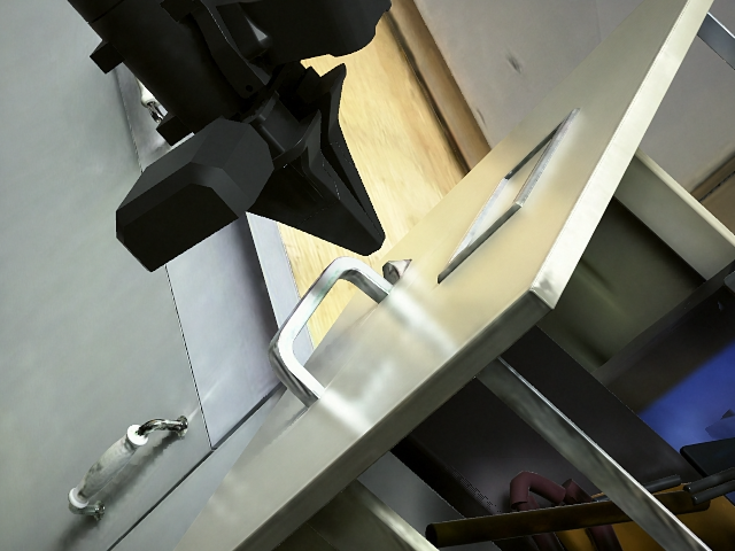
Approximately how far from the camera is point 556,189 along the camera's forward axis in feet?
2.067

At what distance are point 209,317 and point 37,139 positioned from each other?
338 mm

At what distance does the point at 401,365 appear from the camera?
24.73 inches

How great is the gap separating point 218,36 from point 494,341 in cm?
21.3

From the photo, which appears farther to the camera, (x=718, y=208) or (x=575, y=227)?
(x=718, y=208)

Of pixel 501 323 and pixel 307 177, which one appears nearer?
pixel 501 323

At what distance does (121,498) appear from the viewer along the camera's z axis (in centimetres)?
132.0

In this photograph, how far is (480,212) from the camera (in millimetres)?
740

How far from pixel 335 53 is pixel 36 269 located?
836 millimetres

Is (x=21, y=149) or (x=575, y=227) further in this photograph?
(x=21, y=149)

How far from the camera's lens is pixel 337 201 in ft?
2.436

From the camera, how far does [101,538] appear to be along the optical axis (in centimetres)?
133.5

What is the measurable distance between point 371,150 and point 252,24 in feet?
1.911

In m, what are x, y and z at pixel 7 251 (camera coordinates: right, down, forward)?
(-0.315, -0.021, 1.521)

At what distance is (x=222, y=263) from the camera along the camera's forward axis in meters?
1.247

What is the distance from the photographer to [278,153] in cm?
70.9

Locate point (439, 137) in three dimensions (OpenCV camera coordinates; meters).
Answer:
(0.055, -0.106, 1.332)
